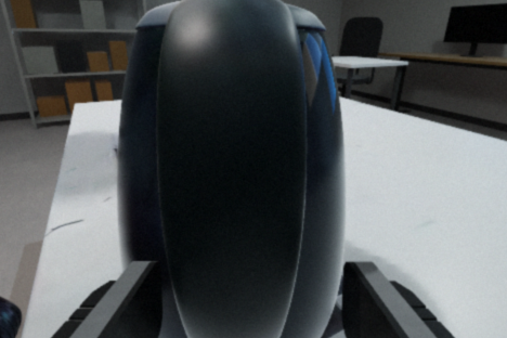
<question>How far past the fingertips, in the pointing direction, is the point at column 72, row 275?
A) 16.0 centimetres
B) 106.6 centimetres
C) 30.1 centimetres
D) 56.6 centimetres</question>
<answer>A</answer>
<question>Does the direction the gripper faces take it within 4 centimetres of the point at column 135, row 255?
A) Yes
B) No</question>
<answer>B</answer>
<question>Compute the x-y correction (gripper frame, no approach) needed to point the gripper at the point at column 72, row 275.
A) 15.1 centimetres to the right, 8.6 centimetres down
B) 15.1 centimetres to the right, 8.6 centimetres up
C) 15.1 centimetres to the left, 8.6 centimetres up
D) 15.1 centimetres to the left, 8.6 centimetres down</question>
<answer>D</answer>
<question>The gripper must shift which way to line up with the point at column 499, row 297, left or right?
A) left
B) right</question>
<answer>B</answer>
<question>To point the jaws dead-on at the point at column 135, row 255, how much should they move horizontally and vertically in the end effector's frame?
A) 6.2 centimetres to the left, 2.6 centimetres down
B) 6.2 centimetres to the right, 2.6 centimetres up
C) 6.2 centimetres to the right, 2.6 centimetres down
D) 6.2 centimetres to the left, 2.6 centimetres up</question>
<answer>A</answer>
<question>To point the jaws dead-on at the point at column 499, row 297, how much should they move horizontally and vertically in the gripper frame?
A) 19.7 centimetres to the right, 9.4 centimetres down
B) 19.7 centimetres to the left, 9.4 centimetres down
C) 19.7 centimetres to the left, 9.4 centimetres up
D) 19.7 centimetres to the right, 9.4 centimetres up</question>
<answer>A</answer>
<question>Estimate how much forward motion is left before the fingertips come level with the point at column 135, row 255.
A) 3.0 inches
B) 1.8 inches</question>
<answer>A</answer>
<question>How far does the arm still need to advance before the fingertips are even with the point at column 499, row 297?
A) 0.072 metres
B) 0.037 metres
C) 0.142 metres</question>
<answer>C</answer>
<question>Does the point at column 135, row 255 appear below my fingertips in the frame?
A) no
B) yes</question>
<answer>A</answer>
